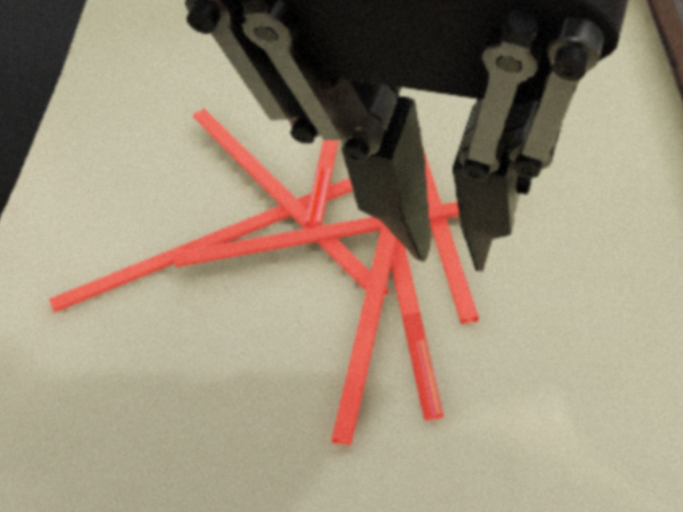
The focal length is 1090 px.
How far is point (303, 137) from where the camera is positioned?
261mm

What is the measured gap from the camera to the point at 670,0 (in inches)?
18.33

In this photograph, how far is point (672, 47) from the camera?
441mm

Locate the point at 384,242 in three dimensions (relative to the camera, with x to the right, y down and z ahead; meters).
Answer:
(0.016, -0.005, 0.396)

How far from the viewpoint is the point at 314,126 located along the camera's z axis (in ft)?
0.82

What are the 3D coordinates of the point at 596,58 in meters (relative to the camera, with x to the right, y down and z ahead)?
(0.048, -0.037, 0.200)

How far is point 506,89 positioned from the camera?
0.709ft

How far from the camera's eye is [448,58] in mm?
223

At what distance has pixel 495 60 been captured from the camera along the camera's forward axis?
0.21m

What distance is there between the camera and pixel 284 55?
230 mm

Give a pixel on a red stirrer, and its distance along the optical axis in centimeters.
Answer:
(345, 406), 35.2 centimeters
